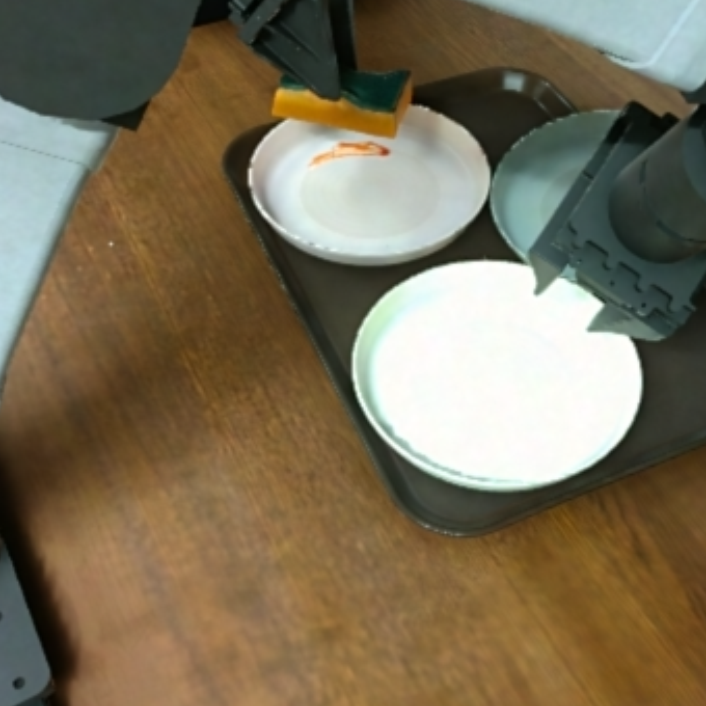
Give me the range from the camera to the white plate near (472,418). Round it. 63 cm
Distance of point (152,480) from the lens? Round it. 61 cm
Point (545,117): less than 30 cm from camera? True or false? false
